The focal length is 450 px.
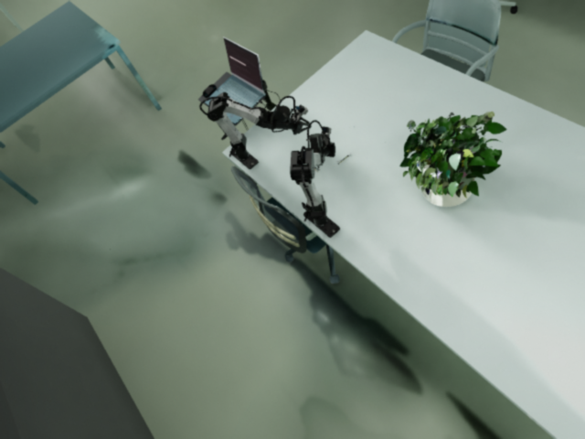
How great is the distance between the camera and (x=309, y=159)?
6.048 ft

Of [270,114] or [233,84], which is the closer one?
[270,114]

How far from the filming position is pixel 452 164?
5.973ft

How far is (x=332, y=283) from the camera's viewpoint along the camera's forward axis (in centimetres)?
278.6

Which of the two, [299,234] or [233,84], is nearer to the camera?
[299,234]

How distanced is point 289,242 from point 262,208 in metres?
0.339

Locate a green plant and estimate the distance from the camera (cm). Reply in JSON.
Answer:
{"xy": [450, 168], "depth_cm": 188.5}

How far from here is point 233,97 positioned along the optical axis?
2615 mm

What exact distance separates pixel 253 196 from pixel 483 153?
1.028 metres

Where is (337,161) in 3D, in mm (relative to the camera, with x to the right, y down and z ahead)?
(235, -302, 2346)

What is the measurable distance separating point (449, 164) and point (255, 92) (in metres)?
1.209

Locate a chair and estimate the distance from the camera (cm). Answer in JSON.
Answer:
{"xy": [292, 227], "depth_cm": 238.4}

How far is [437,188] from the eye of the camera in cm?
190.4

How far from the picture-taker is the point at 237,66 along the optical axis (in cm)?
259.9

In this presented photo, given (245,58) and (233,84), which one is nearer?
(245,58)

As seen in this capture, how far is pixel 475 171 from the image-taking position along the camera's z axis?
74.89 inches

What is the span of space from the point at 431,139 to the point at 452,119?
0.118 m

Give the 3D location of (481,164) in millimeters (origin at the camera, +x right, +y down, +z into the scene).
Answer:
(745, -218, 1782)

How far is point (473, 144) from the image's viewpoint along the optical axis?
1.839 metres
